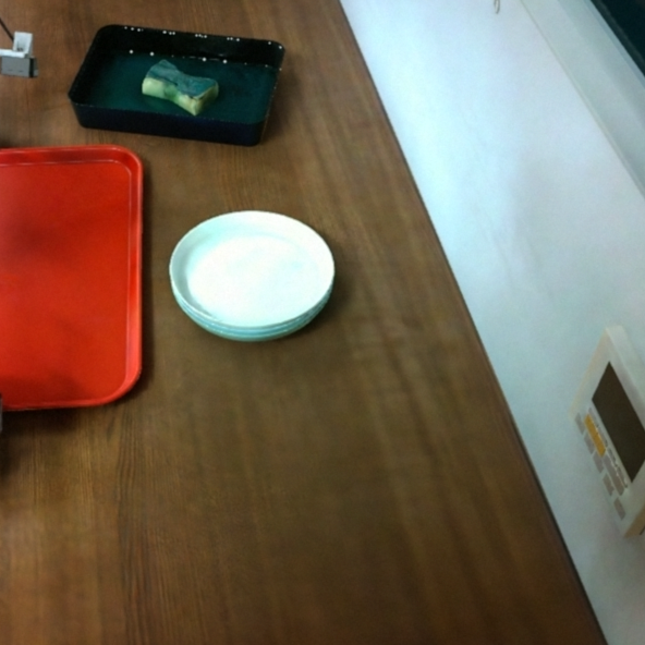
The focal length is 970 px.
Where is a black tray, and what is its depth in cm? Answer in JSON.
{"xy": [104, 74], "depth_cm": 135.4}
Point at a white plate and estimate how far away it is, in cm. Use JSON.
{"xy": [284, 266], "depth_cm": 111.6}
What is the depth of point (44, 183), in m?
1.221
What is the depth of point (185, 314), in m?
1.092
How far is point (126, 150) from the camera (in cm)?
123.7
